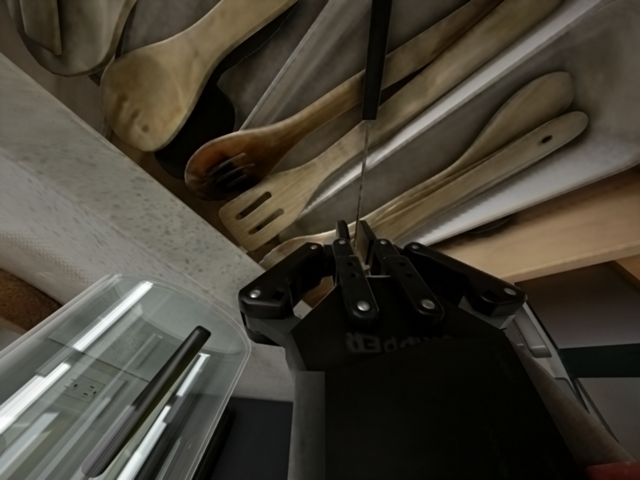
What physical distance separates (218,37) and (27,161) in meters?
0.121

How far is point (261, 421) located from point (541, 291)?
36.2cm

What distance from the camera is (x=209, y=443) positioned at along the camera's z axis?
0.279 m

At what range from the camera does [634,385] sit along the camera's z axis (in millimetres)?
125

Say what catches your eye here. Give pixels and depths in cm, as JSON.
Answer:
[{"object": "pale wooden spoon", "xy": [166, 97], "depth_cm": 15.9}, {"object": "brown wooden spoon", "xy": [294, 129], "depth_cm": 16.3}, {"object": "skewer", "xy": [379, 54], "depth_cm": 12.5}, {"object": "wooden spatula", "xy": [509, 127], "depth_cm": 15.2}, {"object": "wooden utensil", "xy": [390, 117], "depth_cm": 15.7}, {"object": "wooden turner", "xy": [391, 227], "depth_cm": 19.5}]

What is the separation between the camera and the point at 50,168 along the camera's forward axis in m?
0.092

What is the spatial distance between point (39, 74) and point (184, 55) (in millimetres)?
218

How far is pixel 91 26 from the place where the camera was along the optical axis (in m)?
0.144

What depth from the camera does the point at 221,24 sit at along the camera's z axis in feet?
0.404

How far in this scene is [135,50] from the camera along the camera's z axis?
0.147 meters

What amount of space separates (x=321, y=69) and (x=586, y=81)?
0.181 m

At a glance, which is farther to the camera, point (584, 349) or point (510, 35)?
point (584, 349)

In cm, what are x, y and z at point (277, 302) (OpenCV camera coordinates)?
(-1.8, 2.6, 8.3)

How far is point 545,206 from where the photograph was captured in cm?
16.5

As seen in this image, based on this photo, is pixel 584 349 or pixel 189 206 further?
pixel 189 206

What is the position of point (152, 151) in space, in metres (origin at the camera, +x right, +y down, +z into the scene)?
(-0.157, -0.083, 0.186)

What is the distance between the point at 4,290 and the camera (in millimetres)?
185
